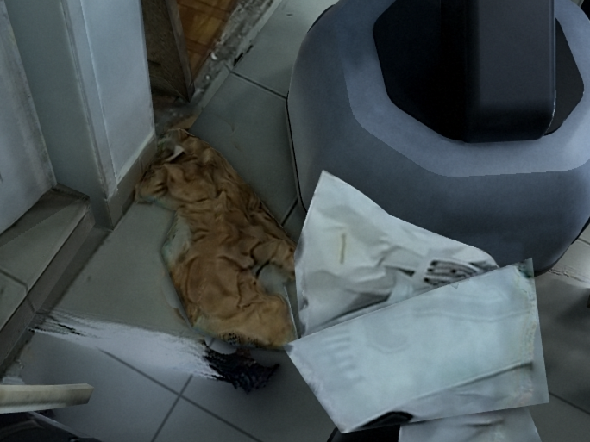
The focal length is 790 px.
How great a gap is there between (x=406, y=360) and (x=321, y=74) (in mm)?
586

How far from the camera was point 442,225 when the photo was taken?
120.8 cm

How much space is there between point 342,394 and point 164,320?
552mm

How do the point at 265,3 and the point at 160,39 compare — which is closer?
the point at 160,39

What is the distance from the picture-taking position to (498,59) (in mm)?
1135

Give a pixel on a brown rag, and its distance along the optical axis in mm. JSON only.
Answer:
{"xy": [216, 263], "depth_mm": 1307}

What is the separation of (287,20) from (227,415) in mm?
836

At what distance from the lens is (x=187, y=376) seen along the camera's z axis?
1258 mm

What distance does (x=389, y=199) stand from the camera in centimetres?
120.9

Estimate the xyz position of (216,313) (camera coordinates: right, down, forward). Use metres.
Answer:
(-0.126, 0.148, 1.275)

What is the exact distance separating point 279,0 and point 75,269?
73.1cm

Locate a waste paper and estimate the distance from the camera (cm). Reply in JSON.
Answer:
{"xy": [454, 350], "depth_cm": 84.9}

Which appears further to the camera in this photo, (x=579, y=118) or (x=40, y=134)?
(x=579, y=118)

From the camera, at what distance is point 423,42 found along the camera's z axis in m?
1.276

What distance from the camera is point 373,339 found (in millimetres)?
864

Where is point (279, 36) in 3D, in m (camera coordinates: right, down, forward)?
(-0.031, -0.380, 1.624)

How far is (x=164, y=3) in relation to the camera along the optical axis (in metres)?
1.172

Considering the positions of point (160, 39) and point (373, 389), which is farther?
point (160, 39)

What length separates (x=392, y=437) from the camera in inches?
38.93
